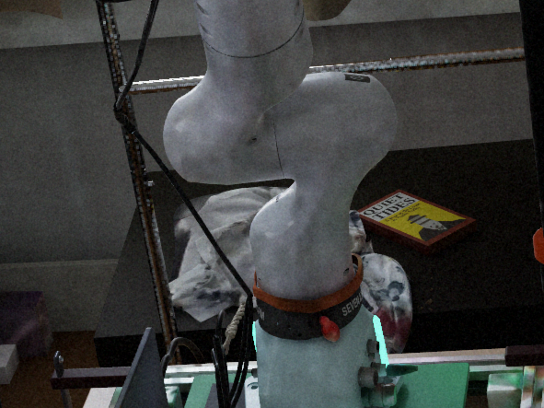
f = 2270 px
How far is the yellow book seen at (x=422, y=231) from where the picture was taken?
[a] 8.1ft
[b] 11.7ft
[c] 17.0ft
b
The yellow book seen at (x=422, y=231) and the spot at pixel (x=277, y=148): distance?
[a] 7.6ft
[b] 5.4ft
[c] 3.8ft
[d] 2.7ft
c
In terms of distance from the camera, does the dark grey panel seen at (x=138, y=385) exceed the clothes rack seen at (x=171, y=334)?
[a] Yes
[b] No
b
